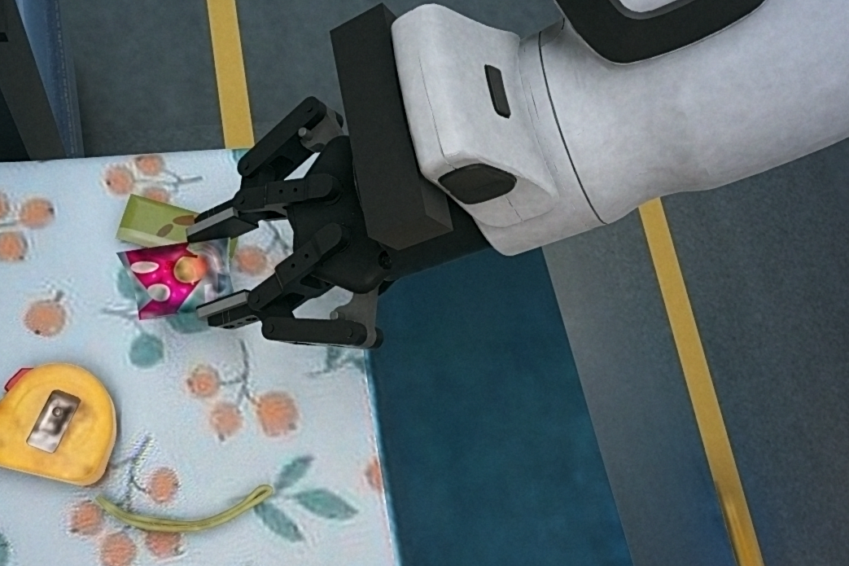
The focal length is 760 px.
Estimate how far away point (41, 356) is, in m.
0.474
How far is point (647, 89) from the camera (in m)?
0.278
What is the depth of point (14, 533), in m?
0.444
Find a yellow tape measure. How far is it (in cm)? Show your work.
Pixel: (69, 426)
Opposite edges: (27, 473), (50, 363)
Apparent size = sqrt((50 - 27)^2 + (473 - 363)^2) = 112 px
Real size: about 6.4 cm
Depth = focal length * real size / apparent size = 760 * 6.4 / 112 = 43.4 cm
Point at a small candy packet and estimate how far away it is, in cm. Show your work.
Pixel: (158, 269)
Opposite edges: (132, 285), (229, 271)
Apparent size = sqrt((229 - 132)^2 + (285 - 271)^2) = 98 px
Real size: about 5.4 cm
Depth = focal length * real size / apparent size = 760 * 5.4 / 98 = 41.9 cm
